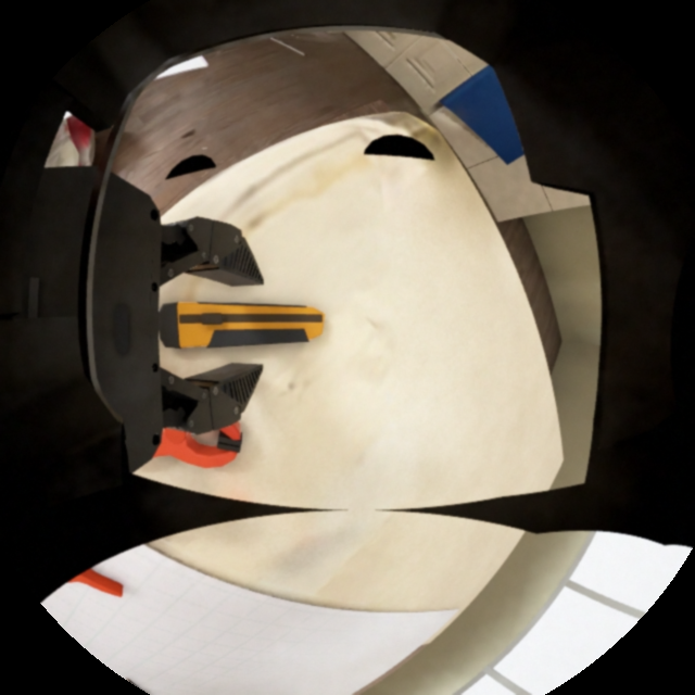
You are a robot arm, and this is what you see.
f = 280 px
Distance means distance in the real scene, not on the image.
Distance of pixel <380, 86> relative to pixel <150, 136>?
1221 millimetres

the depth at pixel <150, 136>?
617 millimetres

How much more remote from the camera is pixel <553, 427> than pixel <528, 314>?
163 millimetres

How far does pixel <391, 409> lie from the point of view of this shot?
303 millimetres

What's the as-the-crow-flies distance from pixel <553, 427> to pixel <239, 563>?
814 millimetres

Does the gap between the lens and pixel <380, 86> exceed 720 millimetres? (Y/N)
Y

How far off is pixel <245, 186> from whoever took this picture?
204 millimetres

